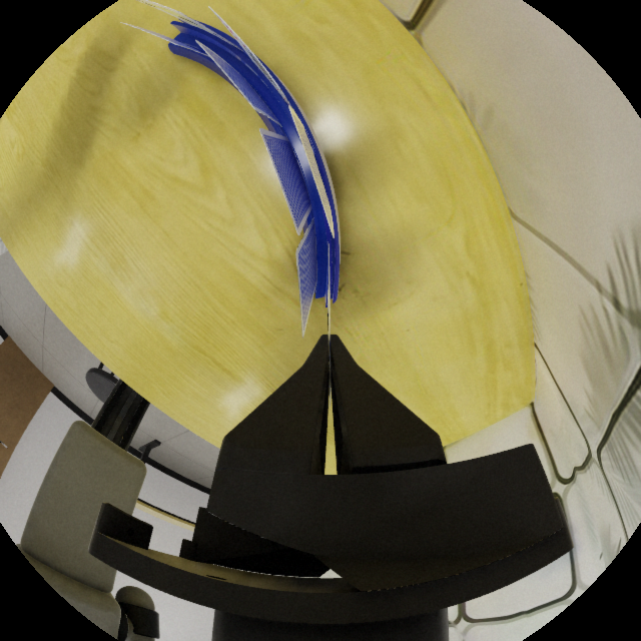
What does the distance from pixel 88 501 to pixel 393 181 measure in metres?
0.593

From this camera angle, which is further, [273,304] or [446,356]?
[446,356]

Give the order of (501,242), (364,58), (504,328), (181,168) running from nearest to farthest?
(364,58) → (181,168) → (501,242) → (504,328)

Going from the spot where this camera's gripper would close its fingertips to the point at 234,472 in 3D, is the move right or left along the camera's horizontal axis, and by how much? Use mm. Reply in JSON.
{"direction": "left", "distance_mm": 20}

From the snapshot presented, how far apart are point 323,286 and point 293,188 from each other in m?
0.107

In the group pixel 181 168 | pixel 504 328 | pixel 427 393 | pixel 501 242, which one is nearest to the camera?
pixel 181 168

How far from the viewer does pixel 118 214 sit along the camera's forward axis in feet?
0.671

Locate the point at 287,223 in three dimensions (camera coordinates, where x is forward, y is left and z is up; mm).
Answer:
(218, 29, 85)

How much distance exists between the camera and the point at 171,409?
401mm

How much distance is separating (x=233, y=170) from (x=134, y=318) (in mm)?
233

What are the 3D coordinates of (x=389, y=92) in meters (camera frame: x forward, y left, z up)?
(0.146, -0.054, 0.181)

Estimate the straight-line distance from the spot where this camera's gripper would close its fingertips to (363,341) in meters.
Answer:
0.177

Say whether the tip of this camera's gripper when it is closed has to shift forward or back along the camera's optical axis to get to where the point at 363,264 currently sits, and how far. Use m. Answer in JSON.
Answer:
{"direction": "forward", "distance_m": 0.118}

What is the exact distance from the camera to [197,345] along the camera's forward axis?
1.000 feet

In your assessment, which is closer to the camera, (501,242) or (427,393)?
(501,242)

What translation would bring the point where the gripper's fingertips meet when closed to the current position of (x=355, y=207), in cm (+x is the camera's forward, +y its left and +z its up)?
(8.7, -2.5, 10.8)

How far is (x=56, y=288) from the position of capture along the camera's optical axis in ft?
0.844

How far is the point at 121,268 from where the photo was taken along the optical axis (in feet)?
0.795

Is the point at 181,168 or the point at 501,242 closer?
the point at 181,168

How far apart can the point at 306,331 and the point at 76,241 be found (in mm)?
323

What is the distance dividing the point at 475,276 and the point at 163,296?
1.134 ft

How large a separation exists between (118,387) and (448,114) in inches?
29.51

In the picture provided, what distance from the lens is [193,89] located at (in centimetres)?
14.1

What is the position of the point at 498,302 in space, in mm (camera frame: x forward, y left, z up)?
(255, -207, 20)

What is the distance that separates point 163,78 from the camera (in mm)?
129

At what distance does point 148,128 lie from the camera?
0.157 meters

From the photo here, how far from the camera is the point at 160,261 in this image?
0.783ft
